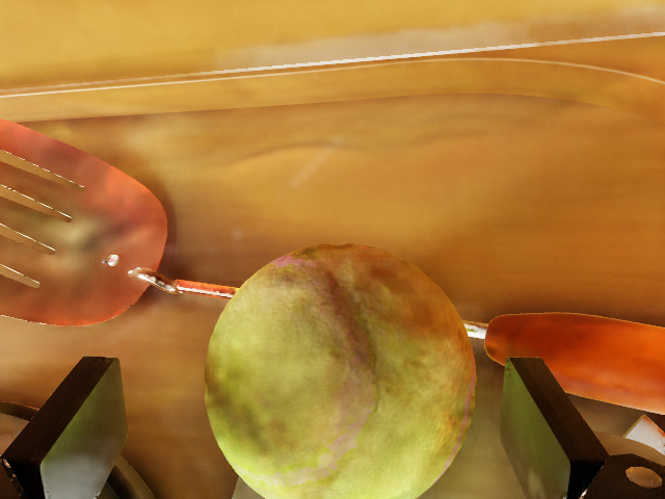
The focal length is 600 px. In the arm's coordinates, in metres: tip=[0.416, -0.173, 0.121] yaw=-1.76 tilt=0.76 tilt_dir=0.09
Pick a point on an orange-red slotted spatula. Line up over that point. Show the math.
Orange-red slotted spatula: pixel (108, 273)
Where the gripper would land: (343, 388)
Gap right in the picture ~ -0.079 m
Gap up in the picture ~ 0.041 m
Picture right, in the arm's axes = (cos(yaw), sin(yaw)) = (cos(-1.76), sin(-1.76)) = (-0.188, -0.982)
Picture up, in the arm's axes = (-sin(yaw), cos(yaw)) = (0.982, -0.188)
Move = gap right * picture right + gap up * picture up = -0.079 * (-0.188, -0.982) + 0.041 * (0.982, -0.188) = (0.055, 0.070) m
Target = tip + move = (0.416, -0.173) + (0.055, 0.070) = (0.471, -0.103) m
Distance to move = sqrt(0.055**2 + 0.070**2) = 0.089 m
Already lined up (within 0.02 m)? 0.089 >= 0.02, so no
